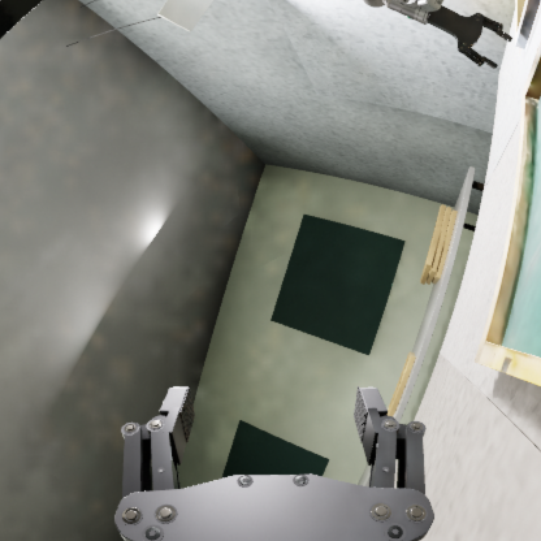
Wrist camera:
Q1. I'd like the distance from the camera to the spot at (233, 515). Measure in mm. Tell me briefly.
A1. Roughly 79 millimeters.

Q2. What's the spatial distance between the spot at (155, 446) and the spot at (463, 497), in mm? Tell me briefly.
A2. roughly 421 millimeters

Q3. Can you tell me which is farther away, the spot at (164, 13) or the spot at (194, 540)? Answer in a sentence.
A3. That would be the spot at (164, 13).

Q4. At what distance from the camera does the spot at (155, 446) appear, in mm? Tell me briefly.
A4. Looks like 107 millimeters.

Q5. How far back from the lens is the spot at (463, 497), in mm? Tell me briefly.
A5. Somewhere near 333 millimeters.

Q6. For this image, determine the depth of the spot at (303, 513). Measure in mm. Tell me briefly.
A6. Roughly 79 millimeters from the viewpoint.

Q7. Estimate how far from the lens the spot at (171, 481) is. Measure in mm. Tell me briefly.
A7. Roughly 92 millimeters.

